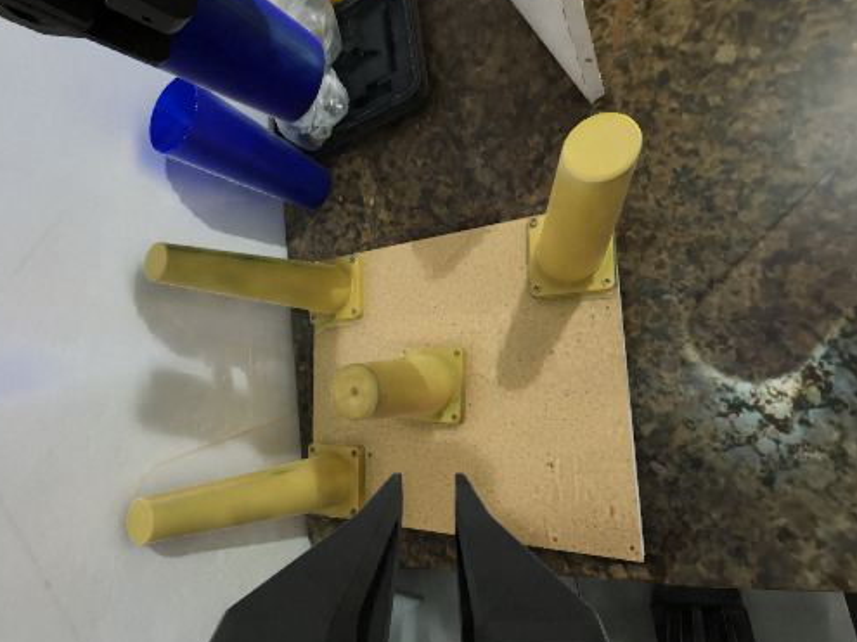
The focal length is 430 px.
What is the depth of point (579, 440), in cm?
30.5
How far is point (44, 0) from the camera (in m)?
0.121
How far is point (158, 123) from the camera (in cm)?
35.9
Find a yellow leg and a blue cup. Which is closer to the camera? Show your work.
Yellow leg: at (431, 383), depth ~ 28.7 cm
Blue cup: at (215, 146), depth ~ 34.7 cm
Comparison: 28.7 < 34.7
Answer: yellow leg
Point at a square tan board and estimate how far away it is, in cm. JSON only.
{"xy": [534, 301], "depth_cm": 33.2}
